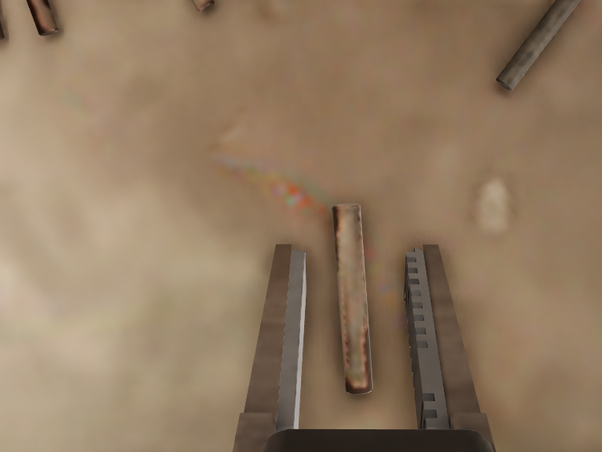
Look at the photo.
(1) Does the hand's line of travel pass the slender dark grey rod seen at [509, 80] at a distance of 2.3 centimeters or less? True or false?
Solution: False
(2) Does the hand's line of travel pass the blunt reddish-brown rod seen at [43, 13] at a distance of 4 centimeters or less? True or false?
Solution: False
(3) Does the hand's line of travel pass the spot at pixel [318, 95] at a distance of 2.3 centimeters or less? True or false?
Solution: False
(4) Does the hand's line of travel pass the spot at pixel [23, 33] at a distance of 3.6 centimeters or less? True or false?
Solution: False
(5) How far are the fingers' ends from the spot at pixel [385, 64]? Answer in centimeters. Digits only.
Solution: 4.6
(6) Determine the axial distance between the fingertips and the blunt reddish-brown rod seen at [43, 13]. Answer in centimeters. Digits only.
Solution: 2.3
